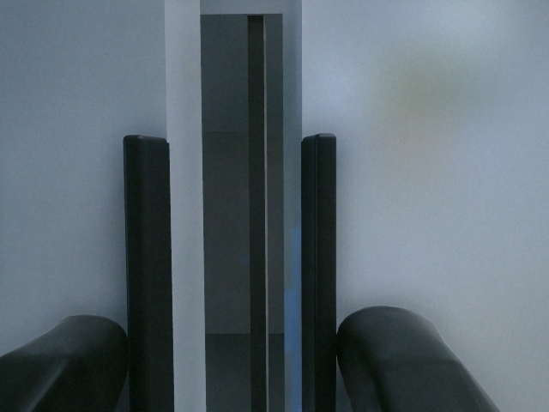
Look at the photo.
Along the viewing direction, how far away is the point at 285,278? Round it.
I'd say 12 cm.
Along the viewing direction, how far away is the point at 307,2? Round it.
I'd say 10 cm.
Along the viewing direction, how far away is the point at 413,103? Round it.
I'd say 10 cm.
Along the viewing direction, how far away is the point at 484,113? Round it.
I'd say 11 cm.
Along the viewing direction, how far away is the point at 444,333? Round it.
I'd say 11 cm.
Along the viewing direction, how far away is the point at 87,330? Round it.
I'd say 8 cm.
